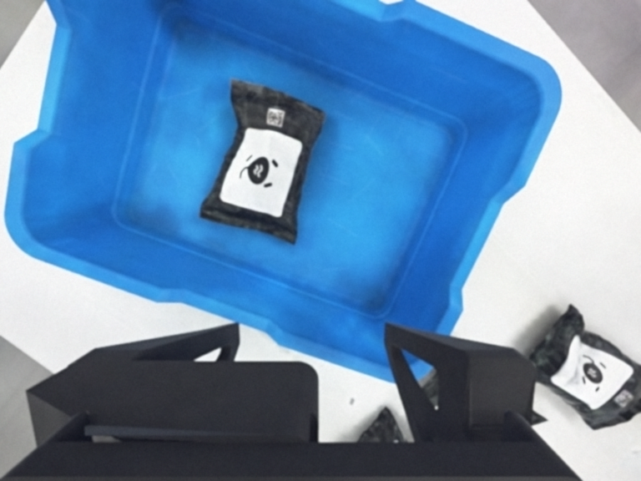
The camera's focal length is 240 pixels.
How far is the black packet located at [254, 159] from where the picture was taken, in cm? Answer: Close to 19.8 cm.
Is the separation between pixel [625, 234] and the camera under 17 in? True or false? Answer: True
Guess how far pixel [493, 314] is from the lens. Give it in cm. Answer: 25.0 cm.
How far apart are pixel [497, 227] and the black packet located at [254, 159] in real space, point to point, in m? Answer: Best guess: 0.241 m.
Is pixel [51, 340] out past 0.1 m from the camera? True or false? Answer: True
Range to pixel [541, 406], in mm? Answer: Roughly 266 mm.
